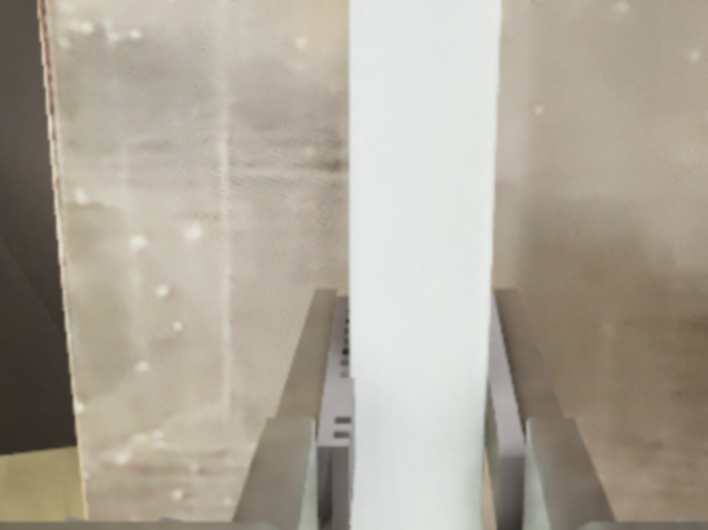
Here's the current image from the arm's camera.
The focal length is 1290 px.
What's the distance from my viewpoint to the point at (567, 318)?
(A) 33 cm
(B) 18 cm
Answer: A
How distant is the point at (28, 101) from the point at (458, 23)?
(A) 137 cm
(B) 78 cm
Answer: B
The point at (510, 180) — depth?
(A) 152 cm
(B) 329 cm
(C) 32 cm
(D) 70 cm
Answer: C
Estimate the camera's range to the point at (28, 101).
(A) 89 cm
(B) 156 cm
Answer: A
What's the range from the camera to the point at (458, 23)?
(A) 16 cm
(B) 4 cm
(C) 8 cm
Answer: A
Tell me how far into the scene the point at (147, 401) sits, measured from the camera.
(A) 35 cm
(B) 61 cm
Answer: A
